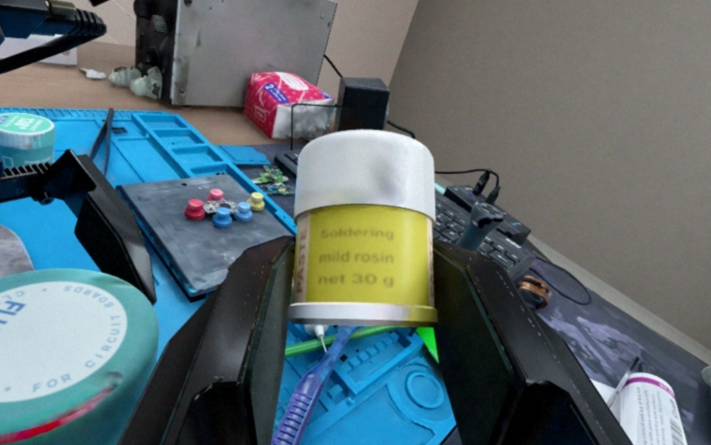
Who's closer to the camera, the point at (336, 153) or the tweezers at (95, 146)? The point at (336, 153) is nearer.
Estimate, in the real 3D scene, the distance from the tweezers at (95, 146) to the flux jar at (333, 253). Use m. roughly 0.351 m
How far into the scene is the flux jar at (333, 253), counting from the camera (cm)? Approximately 7.7 cm.
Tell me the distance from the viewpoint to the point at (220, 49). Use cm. The depth is 47.1 cm.
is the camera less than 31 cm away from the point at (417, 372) Yes
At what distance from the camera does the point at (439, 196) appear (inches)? 17.8 in or so.
